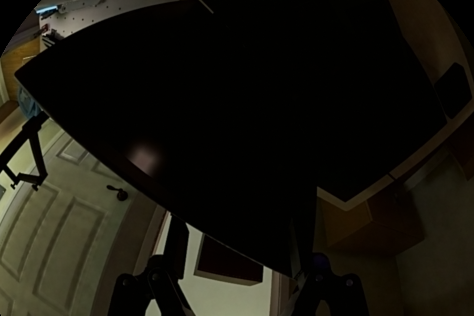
[request] What side-to-side motion aligns the claw with the laptop near 234,143?
[reply] 3mm to the left
[request] What's the lateral misalignment of point 189,124 relative to the jaws?
[reply] 32mm to the left
[request] Nearer to the end effector: point 247,175 or point 317,79?
[reply] point 247,175
[request] Would the gripper still be short of the laptop near 234,143 after advancing 100mm in the direction it points? (Y/N)
[reply] N
